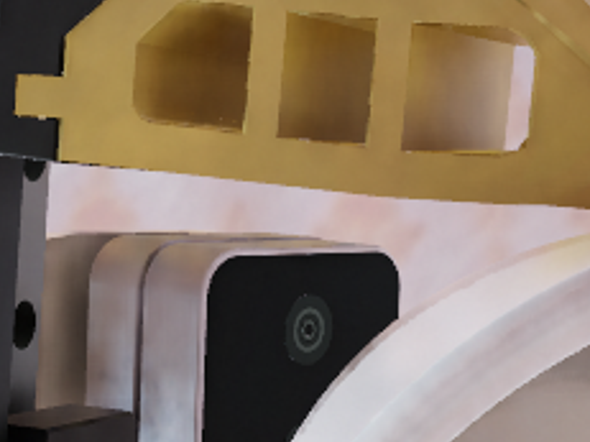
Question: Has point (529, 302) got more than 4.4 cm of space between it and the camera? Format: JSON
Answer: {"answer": true}

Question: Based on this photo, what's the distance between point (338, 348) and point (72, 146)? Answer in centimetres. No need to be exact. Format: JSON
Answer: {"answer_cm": 11}

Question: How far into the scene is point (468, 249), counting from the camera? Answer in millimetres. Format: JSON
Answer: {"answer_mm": 969}

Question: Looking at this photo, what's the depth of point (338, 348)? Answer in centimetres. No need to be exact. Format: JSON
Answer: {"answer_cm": 25}

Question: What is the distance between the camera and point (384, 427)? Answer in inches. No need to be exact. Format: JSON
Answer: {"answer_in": 4}

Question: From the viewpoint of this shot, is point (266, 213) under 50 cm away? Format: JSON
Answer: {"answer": false}

